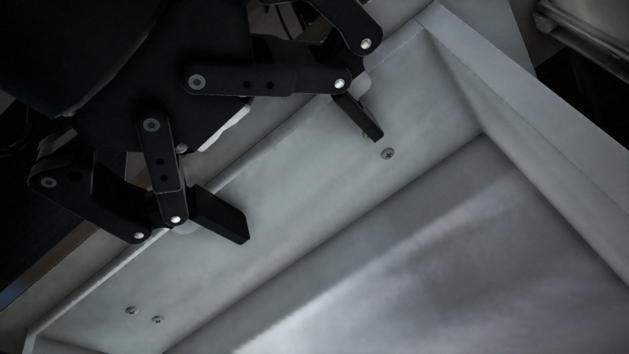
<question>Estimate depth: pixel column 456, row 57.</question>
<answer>about 17.8 centimetres</answer>
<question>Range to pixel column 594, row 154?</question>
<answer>about 12.4 centimetres</answer>
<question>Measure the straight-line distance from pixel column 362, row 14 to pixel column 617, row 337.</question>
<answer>about 16.1 centimetres</answer>
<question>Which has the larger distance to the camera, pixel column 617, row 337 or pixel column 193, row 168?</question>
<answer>pixel column 193, row 168</answer>
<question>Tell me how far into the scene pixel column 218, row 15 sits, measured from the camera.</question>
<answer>about 14.9 centimetres</answer>
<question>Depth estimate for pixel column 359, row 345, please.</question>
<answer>about 23.2 centimetres</answer>
